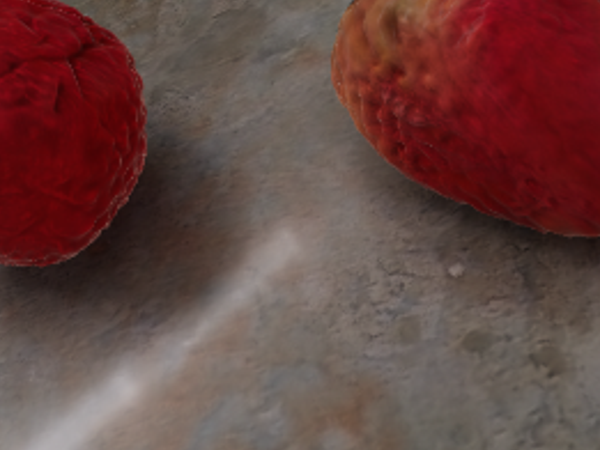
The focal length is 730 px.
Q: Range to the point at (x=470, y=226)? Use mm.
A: The depth of the point at (x=470, y=226) is 169 mm.
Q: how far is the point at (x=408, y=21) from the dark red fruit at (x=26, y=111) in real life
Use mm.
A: The distance of the dark red fruit at (x=26, y=111) from the point at (x=408, y=21) is about 75 mm.
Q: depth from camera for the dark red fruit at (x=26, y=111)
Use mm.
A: The distance between the lens and the dark red fruit at (x=26, y=111) is 135 mm.
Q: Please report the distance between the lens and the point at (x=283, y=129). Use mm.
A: The point at (x=283, y=129) lies at roughly 193 mm from the camera.
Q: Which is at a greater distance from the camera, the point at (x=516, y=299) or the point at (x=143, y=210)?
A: Comparing the point at (x=516, y=299) with the point at (x=143, y=210), the object at greater depth is the point at (x=143, y=210).
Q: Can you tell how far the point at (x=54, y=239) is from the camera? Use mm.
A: Relative to the camera, the point at (x=54, y=239) sits at a depth of 153 mm.
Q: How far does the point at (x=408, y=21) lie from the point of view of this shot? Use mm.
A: From where the picture was taken, the point at (x=408, y=21) is about 137 mm away.
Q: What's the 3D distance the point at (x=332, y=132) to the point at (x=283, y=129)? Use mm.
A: distance from the point at (x=332, y=132) to the point at (x=283, y=129) is roughly 13 mm
